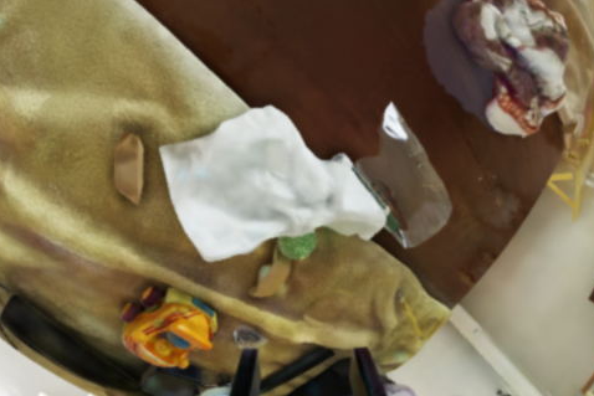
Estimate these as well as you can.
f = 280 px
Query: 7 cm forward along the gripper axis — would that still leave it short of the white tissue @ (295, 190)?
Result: yes
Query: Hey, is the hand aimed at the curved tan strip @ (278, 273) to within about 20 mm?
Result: no
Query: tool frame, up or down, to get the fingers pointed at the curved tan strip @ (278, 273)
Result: In the gripper frame, the vertical direction toward the curved tan strip @ (278, 273) is down.
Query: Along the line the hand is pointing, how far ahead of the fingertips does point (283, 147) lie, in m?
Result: Point (283, 147): 0.109 m.
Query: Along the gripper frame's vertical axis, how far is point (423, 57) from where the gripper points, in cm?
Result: The up/down move of the end effector in its own frame that lines it up with point (423, 57) is 20.8 cm up.
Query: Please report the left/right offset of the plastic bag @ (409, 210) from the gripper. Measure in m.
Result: 0.115 m to the right to line up with the plastic bag @ (409, 210).
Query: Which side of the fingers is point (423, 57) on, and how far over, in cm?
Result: Roughly 13.8 cm to the right for point (423, 57).
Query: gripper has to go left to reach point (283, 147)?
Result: yes
